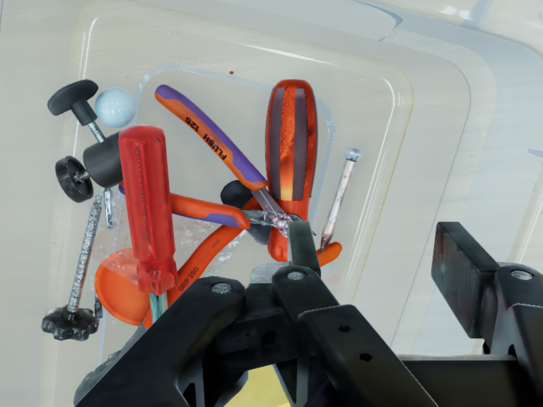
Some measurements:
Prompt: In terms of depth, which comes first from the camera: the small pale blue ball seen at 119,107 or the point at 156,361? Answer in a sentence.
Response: That's the point at 156,361.

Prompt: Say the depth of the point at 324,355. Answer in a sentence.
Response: The depth is 9.2 cm.

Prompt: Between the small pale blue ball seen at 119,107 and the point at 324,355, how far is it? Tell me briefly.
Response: About 23.9 cm.

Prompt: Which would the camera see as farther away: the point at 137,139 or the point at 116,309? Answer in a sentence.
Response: The farther one is the point at 116,309.

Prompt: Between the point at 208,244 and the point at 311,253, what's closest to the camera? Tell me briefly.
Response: Going with the point at 311,253.

